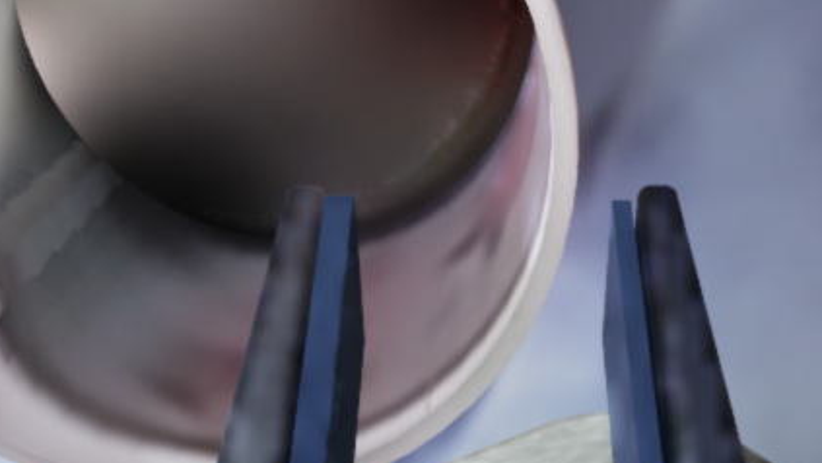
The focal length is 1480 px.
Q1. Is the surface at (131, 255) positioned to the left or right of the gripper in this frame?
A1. Left, judging by the image.

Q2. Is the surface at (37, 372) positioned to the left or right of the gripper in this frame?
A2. Left, judging by the image.

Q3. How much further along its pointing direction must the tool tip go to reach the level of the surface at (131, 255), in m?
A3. Roughly 0.067 m ahead of the tips.

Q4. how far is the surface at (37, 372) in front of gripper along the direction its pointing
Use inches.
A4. Approximately 1.4 in.

